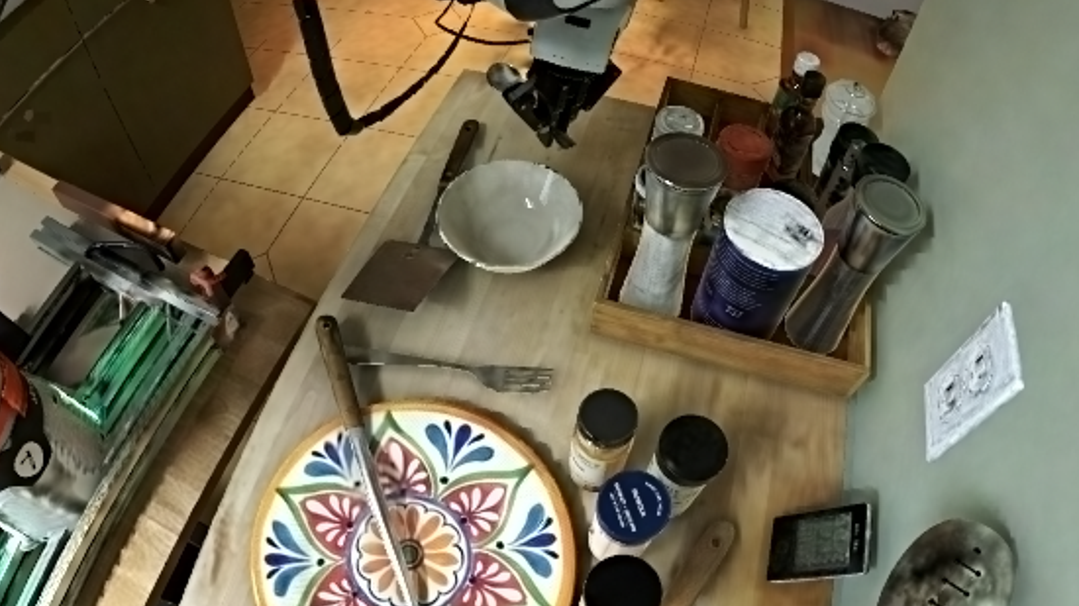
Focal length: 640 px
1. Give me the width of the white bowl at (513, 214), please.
145 mm
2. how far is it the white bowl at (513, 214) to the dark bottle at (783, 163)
314 mm
